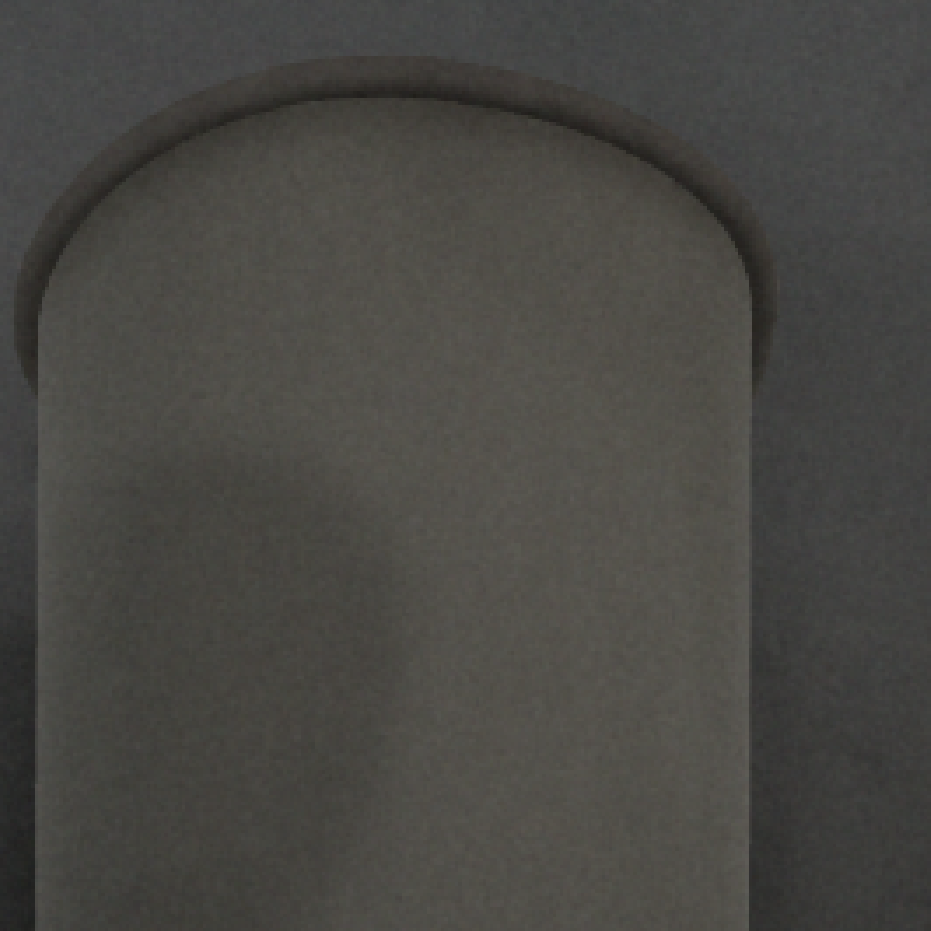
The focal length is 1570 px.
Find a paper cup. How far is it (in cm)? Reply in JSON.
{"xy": [320, 673], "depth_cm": 10.1}
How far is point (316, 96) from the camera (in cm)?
11.3
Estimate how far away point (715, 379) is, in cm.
12.0
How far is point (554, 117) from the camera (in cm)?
11.4
